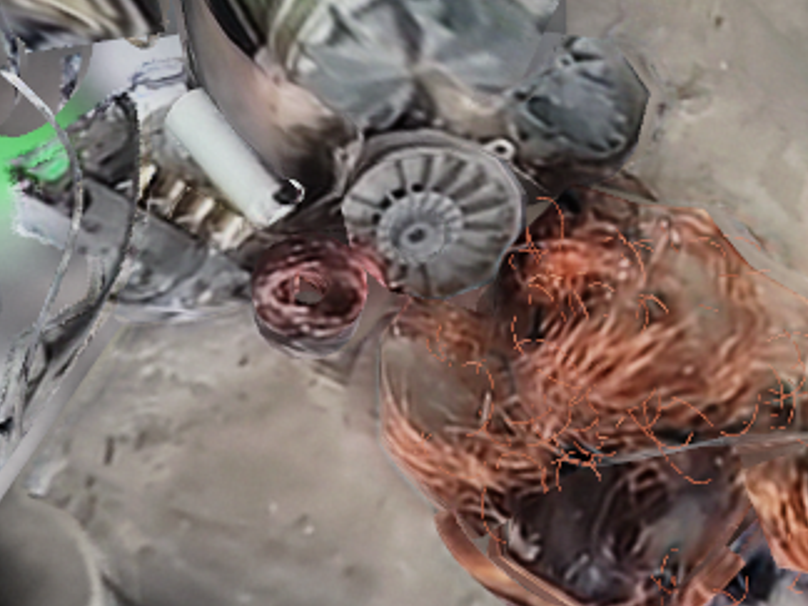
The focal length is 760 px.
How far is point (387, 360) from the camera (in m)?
0.368
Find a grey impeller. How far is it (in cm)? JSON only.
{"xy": [397, 210], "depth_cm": 36.4}
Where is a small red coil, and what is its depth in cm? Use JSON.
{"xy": [303, 325], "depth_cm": 34.6}
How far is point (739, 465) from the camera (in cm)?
35.4
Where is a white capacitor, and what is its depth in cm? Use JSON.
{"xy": [253, 185], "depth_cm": 37.8}
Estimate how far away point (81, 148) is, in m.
0.388
